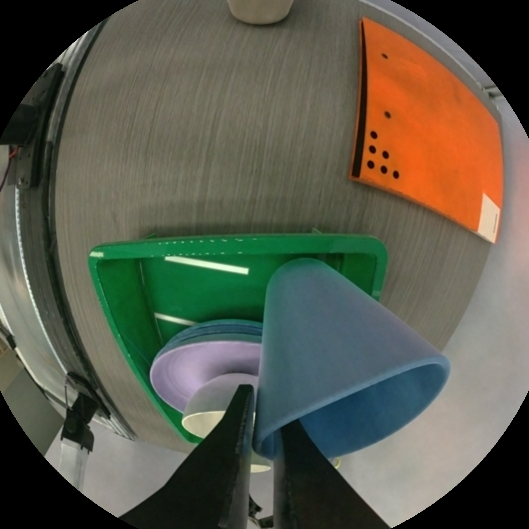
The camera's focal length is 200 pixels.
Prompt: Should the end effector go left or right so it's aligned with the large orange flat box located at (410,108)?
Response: right

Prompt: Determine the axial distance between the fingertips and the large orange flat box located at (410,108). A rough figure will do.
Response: about 2 in

